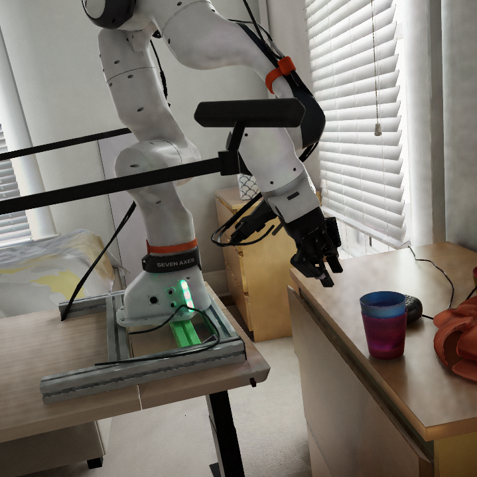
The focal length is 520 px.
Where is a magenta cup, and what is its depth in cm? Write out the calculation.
Pixel: (386, 341)
Endpoints: (365, 336), (405, 333)
Size in the image = sqrt((405 - 365)^2 + (336 - 333)^2) = 40 px
Physical size: about 6.5 cm
Distance = focal length * physical size / size in the image = 520 * 6.5 / 40 = 84.5 cm
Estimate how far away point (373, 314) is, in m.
0.86
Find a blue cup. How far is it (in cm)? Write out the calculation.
Pixel: (384, 310)
Endpoints: (360, 305), (405, 305)
Size in the image = 405 - 360 = 45 px
Physical size: about 7.3 cm
Distance = focal length * physical size / size in the image = 520 * 7.3 / 45 = 84.4 cm
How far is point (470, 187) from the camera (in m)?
1.38
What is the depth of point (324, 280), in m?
0.97
